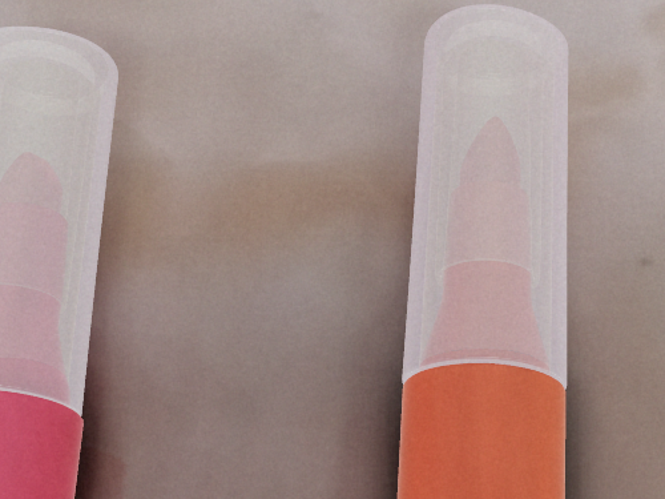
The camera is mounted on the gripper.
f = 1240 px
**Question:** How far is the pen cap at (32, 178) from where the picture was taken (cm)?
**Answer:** 11.8 centimeters, roughly.

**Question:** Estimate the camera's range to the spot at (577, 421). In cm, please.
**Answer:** Around 11.9 centimeters.

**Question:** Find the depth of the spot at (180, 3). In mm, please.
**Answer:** About 142 millimeters from the camera.

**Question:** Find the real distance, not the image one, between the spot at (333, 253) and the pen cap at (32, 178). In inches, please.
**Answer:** About 1.2 inches, straight-line.

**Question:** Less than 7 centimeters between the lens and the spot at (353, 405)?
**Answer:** No.

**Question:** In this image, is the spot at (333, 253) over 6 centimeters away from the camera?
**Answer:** Yes.

